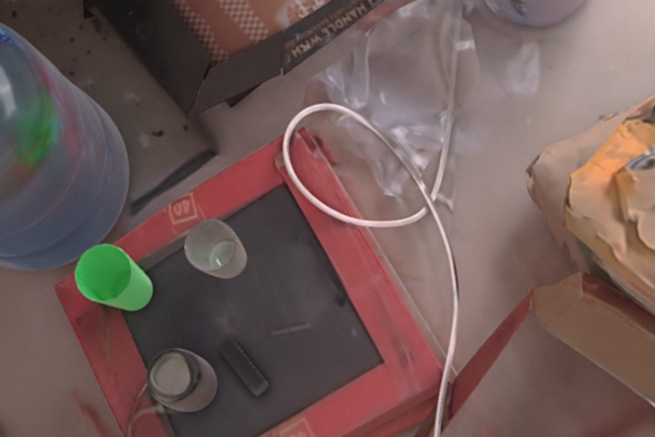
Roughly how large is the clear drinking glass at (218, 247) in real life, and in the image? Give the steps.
Real size ~ 6.8 cm
Endpoints: (192, 265), (237, 236)
Size in the image = sqrt((237 - 192)**2 + (265 - 236)**2) = 54 px
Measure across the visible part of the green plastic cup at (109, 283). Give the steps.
Real size ~ 7.1 cm
Endpoints: (93, 300), (133, 261)
Size in the image = sqrt((133 - 93)**2 + (300 - 261)**2) = 56 px
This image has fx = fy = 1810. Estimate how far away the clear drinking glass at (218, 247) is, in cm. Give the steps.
Depth = focal length * real size / size in the image = 1810 * 6.8 / 54 = 227.9 cm
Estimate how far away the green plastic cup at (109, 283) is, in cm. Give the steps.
Depth = focal length * real size / size in the image = 1810 * 7.1 / 56 = 229.5 cm
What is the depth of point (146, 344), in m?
2.38
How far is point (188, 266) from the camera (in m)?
2.39
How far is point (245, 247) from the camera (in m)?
2.39
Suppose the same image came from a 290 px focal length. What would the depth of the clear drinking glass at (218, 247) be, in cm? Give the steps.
Depth = focal length * real size / size in the image = 290 * 6.8 / 54 = 36.5 cm
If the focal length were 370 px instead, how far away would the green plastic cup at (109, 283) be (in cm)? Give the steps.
Depth = focal length * real size / size in the image = 370 * 7.1 / 56 = 46.9 cm
